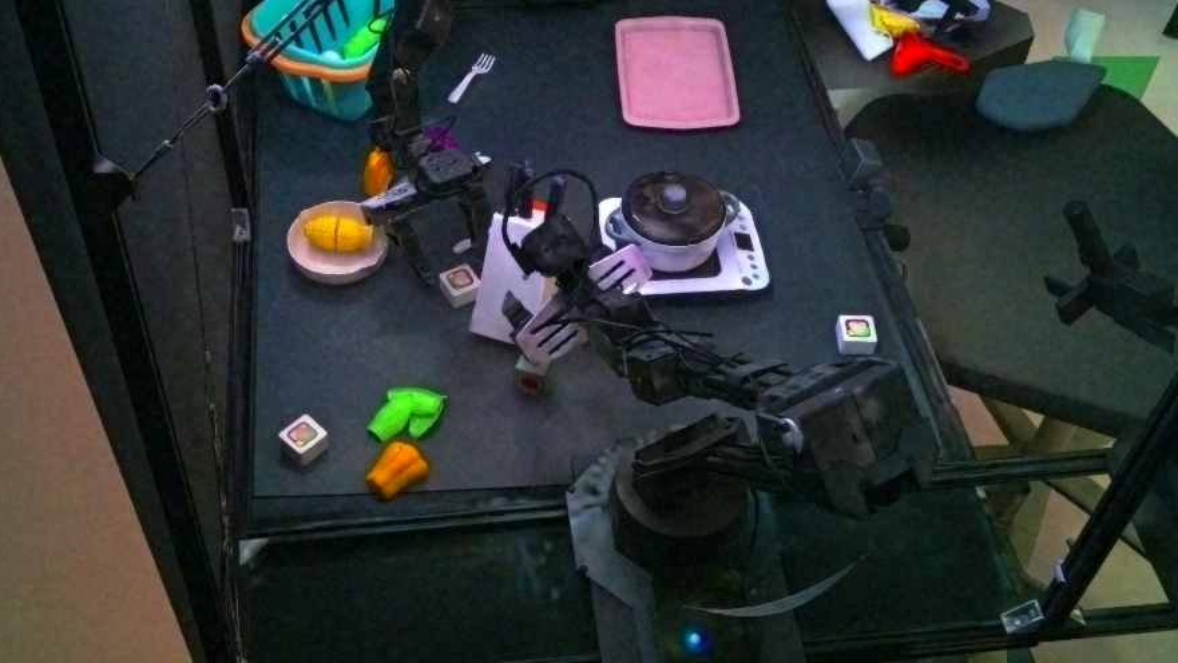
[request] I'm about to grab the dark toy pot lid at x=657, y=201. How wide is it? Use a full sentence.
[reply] The breadth of the dark toy pot lid at x=657, y=201 is about 12 centimeters.
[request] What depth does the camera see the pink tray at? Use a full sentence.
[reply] The z-distance from the camera to the pink tray is 184 centimeters.
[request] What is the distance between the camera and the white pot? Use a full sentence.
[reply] From the viewpoint of this photo, the white pot is 150 centimeters away.
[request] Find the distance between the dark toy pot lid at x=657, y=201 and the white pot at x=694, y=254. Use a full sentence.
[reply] The actual distance between the dark toy pot lid at x=657, y=201 and the white pot at x=694, y=254 is close to 7 centimeters.
